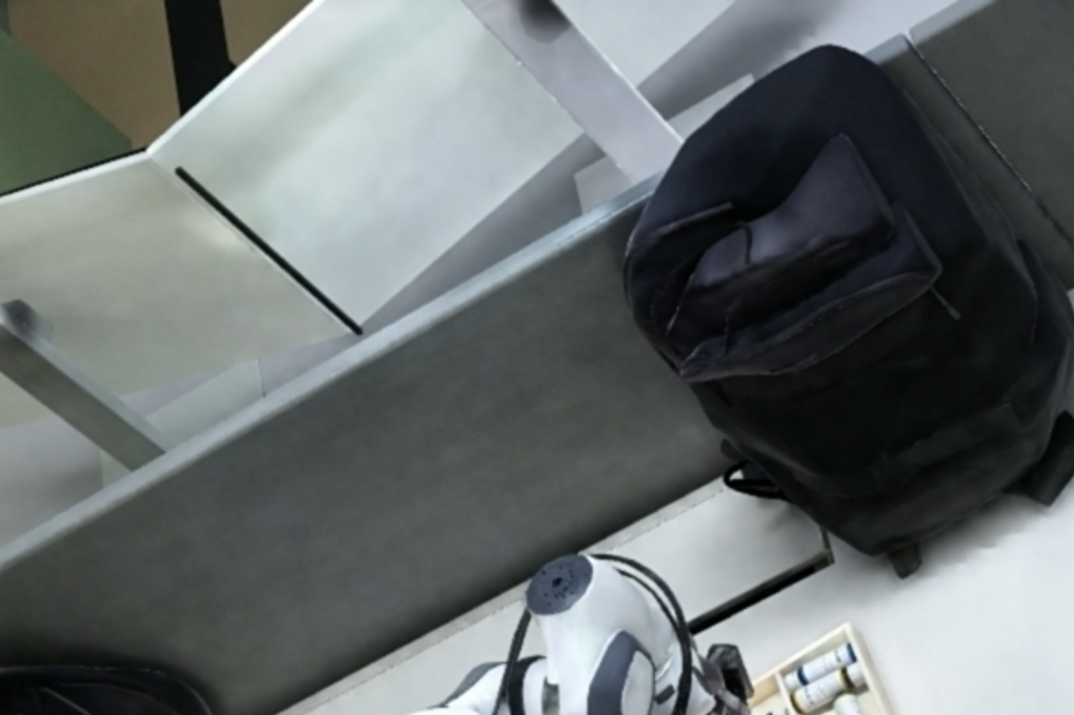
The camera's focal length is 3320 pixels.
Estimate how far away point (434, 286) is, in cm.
383.9
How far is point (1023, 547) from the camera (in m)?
3.23
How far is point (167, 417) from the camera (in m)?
3.97
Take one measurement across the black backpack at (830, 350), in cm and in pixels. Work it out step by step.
True span ≈ 36.5 cm
Edges: (722, 439), (1002, 212)
Apparent span = √((1002 - 722)² + (439 - 212)²) = 360 px
